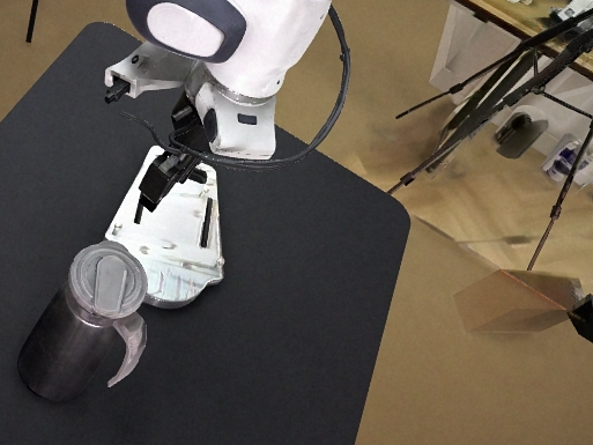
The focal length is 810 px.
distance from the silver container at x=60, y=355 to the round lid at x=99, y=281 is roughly 5.0in
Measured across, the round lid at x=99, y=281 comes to 3.4in.
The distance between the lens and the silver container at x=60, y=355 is 36.8in.
